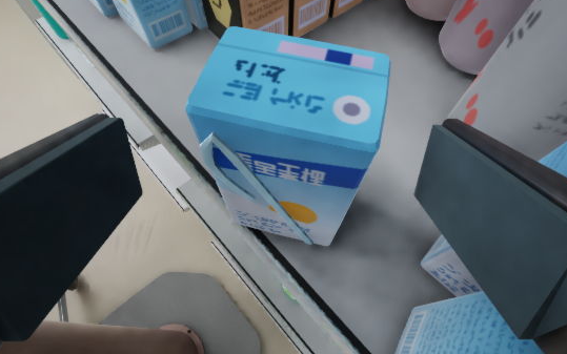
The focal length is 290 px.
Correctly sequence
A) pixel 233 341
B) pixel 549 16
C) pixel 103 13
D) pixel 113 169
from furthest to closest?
1. pixel 233 341
2. pixel 103 13
3. pixel 549 16
4. pixel 113 169

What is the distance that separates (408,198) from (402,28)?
0.147m

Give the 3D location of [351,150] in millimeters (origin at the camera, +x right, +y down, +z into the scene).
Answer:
(17, -6, 72)

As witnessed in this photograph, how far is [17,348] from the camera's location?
0.292m

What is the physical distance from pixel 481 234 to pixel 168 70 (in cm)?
20.8

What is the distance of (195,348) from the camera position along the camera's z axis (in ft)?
2.745

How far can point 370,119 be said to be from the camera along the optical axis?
0.241 ft

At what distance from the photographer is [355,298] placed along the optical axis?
13.3 cm

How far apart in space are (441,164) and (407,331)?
0.287 feet

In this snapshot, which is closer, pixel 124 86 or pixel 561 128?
pixel 561 128

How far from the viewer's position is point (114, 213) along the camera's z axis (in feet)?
0.220

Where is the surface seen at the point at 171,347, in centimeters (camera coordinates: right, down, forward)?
(-25.9, 39.7, 67.4)

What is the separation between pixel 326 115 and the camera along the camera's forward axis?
74 millimetres

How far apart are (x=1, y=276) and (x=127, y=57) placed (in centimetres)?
21.0

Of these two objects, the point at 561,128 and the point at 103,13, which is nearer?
the point at 561,128

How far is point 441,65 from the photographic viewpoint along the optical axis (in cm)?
21.0

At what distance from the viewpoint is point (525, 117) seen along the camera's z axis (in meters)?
0.124

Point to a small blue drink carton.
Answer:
[301,108]
